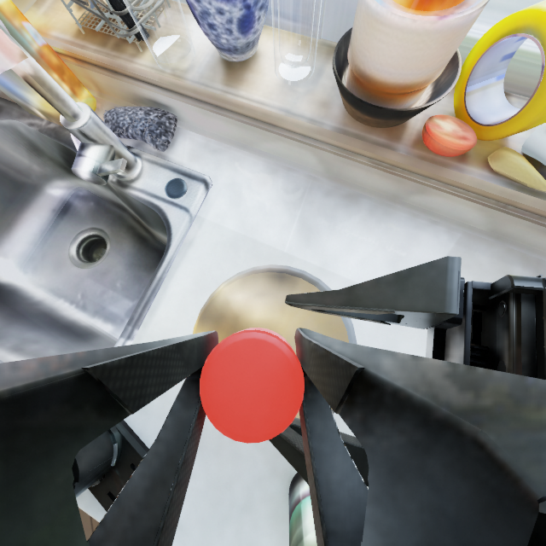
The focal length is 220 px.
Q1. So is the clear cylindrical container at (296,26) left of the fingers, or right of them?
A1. Easy: right.

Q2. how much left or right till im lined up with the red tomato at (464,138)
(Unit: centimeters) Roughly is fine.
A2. 24 centimeters to the right, roughly.

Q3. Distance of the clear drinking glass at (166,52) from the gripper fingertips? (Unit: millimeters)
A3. The fingertips are 447 millimeters from the clear drinking glass at (166,52).

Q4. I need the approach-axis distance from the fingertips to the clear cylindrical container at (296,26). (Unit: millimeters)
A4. Close to 240 millimeters.

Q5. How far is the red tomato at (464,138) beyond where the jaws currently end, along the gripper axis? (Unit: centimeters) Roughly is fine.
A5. Approximately 22 centimeters.

